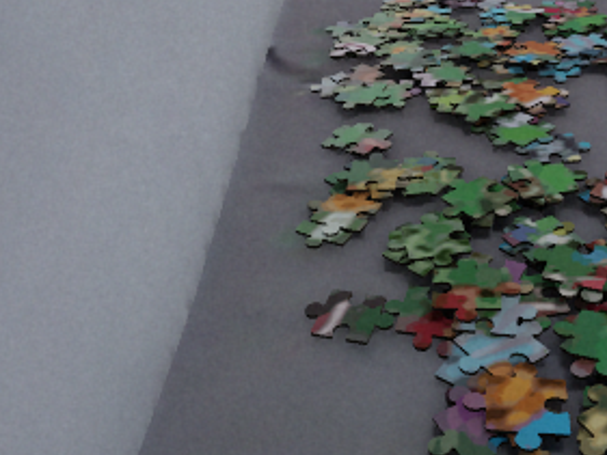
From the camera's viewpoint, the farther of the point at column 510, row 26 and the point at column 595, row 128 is the point at column 510, row 26.
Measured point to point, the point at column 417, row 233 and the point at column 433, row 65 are 175 millimetres apart.
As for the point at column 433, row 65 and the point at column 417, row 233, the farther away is the point at column 433, row 65.
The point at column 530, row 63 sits 457 millimetres from the camera.
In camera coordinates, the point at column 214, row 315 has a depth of 321 millimetres.
